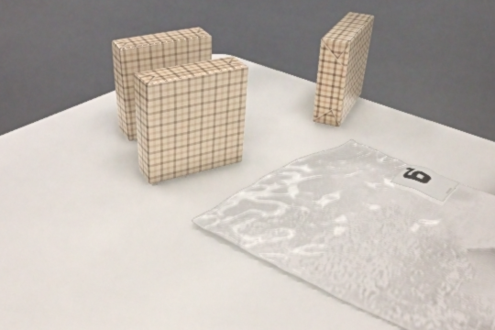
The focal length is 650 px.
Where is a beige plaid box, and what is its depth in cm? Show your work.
Position in the image: (329, 102)
Endpoints: (331, 125), (350, 12)
Size in pixels = √((350 − 331)² + (125 − 12)²) = 115 px
True size ≈ 13.5 cm
Distance = focal length × true size / size in pixels = 650 × 13.5 / 115 = 76.3 cm
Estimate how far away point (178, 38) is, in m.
0.672
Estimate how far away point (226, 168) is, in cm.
64.9
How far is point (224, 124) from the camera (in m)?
0.623
